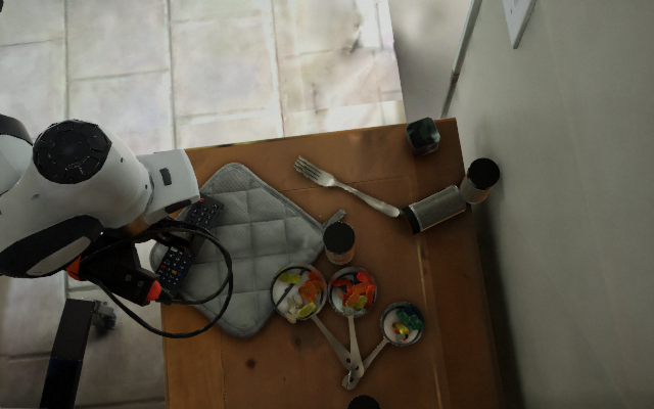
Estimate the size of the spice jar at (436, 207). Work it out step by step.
Physical size ≈ 7.7 cm
Endpoints: (416, 217), (462, 195)
Size in the image = √((462 − 416)² + (217 − 195)²) = 51 px
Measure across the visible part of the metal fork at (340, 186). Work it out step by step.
Physical size ≈ 17.5 cm
Endpoints: (295, 162), (395, 216)
Size in the image = √((395 − 295)² + (216 − 162)²) = 114 px
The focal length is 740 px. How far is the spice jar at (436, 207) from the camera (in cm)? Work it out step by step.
Depth = focal length × physical size / size in the image = 740 × 7.7 / 51 = 111.7 cm
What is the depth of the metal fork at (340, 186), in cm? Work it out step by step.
Depth = focal length × physical size / size in the image = 740 × 17.5 / 114 = 113.6 cm
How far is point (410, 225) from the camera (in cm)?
108.1
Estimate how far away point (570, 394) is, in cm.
83.6
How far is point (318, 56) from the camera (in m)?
2.17
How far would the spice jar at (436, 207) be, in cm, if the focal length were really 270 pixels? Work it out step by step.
Depth = focal length × physical size / size in the image = 270 × 7.7 / 51 = 40.8 cm
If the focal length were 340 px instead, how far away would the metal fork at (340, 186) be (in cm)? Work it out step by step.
Depth = focal length × physical size / size in the image = 340 × 17.5 / 114 = 52.2 cm
